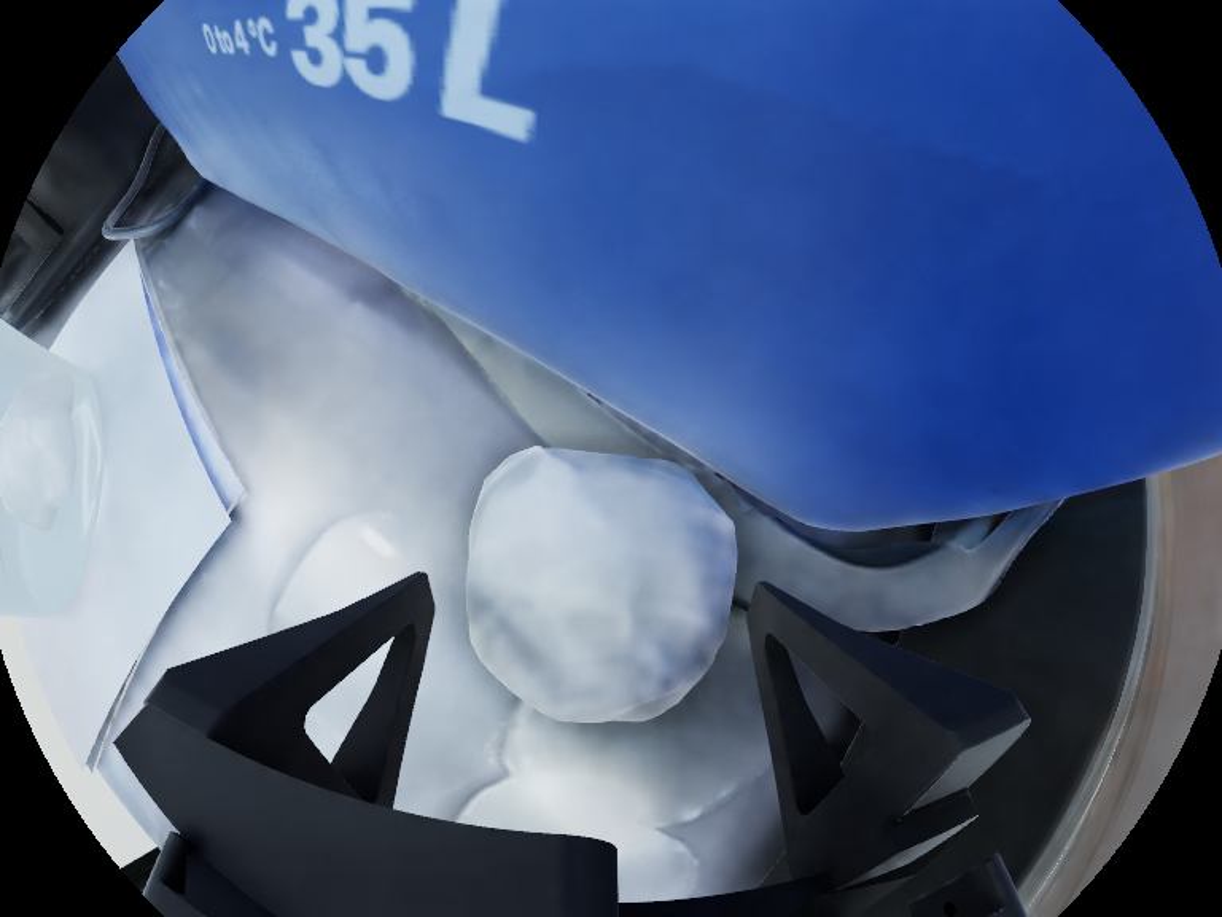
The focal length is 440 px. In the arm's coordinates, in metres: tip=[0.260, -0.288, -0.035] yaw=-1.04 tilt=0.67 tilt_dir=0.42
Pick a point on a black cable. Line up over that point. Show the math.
Black cable: pixel (188, 198)
Going straight down, the gripper lands at: (582, 592)
Gap right in the picture ≈ -0.291 m
Gap up in the picture ≈ 0.221 m
Picture right, in the arm's axes = (cos(yaw), sin(yaw)) = (cos(-1.04), sin(-1.04)) = (0.506, -0.862)
Picture up, in the arm's axes = (-sin(yaw), cos(yaw)) = (0.862, 0.506)
Move = gap right × picture right + gap up × picture up = -0.291 × (0.506, -0.862) + 0.221 × (0.862, 0.506) = (0.043, 0.363) m
Target = tip + move = (0.260, -0.288) + (0.043, 0.363) = (0.303, 0.075) m
Length of the move = √(0.043² + 0.363²) = 0.366 m
Already lined up (within 0.02 m)? 0.366 ≥ 0.02, so no
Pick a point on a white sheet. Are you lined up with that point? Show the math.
White sheet: pixel (147, 548)
Going straight down, the gripper lands at: (582, 592)
Gap right in the picture ≈ -0.206 m
Gap up in the picture ≈ -0.005 m (as if seen from straight overhead; perspective puts the point's pixel above the landing spot)
Picture right, in the arm's axes = (cos(yaw), sin(yaw)) = (cos(-1.04), sin(-1.04)) = (0.506, -0.862)
Picture up, in the arm's axes = (-sin(yaw), cos(yaw)) = (0.862, 0.506)
Move = gap right × picture right + gap up × picture up = -0.206 × (0.506, -0.862) + (-0.005) × (0.862, 0.506) = (-0.109, 0.175) m
Target = tip + move = (0.260, -0.288) + (-0.109, 0.175) = (0.151, -0.113) m
Length of the move = √((-0.109)² + 0.175²) = 0.206 m
Lined up (within 0.02 m)? 0.206 ≥ 0.02, so no
